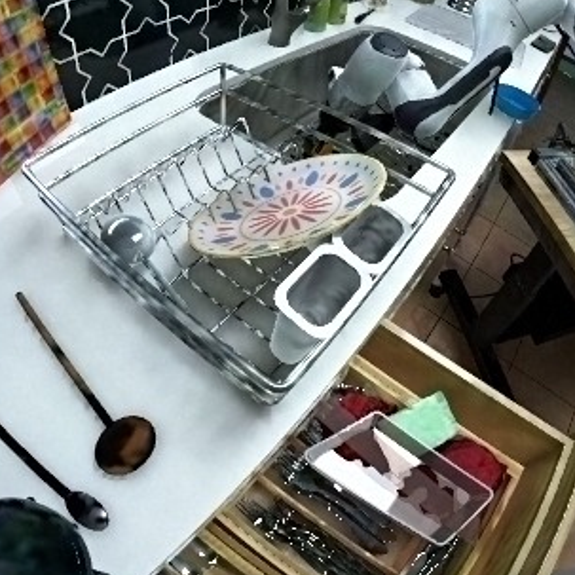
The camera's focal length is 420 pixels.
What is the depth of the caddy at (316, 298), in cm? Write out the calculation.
Real size: about 17.3 cm
Opposite edges: (269, 346), (400, 215)
Size in pixels = sqrt((400 - 269)^2 + (346 - 215)^2) = 185 px
Depth = focal length * real size / size in pixels = 420 * 17.3 / 185 = 39.3 cm
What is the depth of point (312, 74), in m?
1.02
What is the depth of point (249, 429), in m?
0.37
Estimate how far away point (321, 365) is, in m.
0.42
